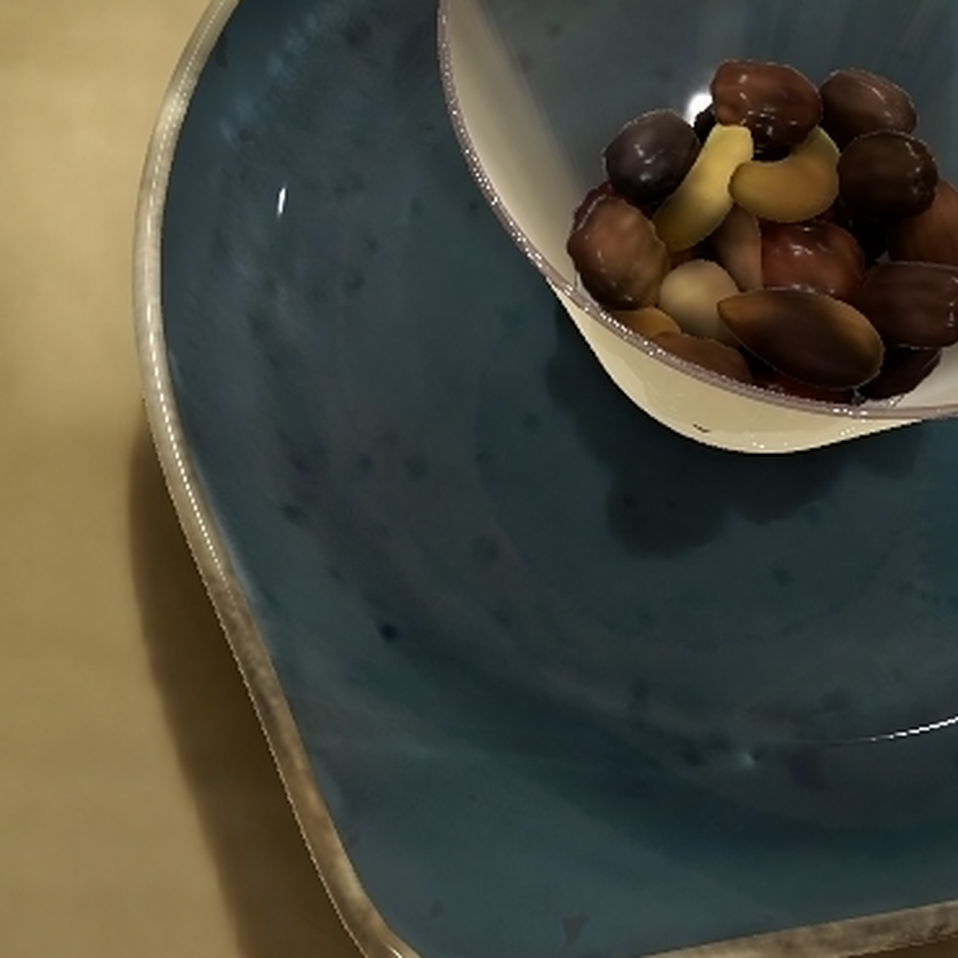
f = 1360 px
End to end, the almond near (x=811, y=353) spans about 0.023 meters.
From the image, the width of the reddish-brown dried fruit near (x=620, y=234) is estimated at 0.014 meters.
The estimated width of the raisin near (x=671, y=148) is 0.015 meters.
